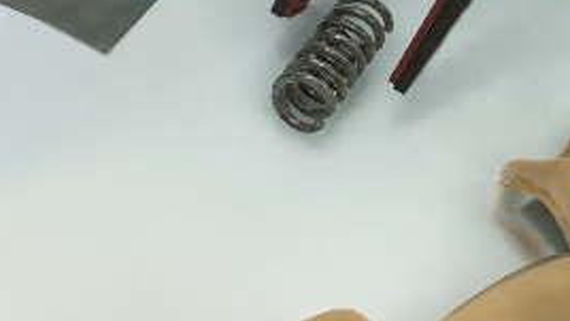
How far is point 69,200 away from the metal spring near 356,66, in cm? Just the number.
12
Range to the metal spring near 356,66, in cm? Just the number.
57
How far is point 13,283 located from point 481,249, in cm? Just the number.
17
From the camera, how far is point 69,200, in cm? Just the number.
52
How much is the distance from point 522,256 to point 149,268, in cm? Just the number.
14
Tell me the distance from the viewpoint to point 522,256. Use cm. Just the number.
56
Determine the distance from point 432,217 to point 252,198. Use cm. Just the number.
7
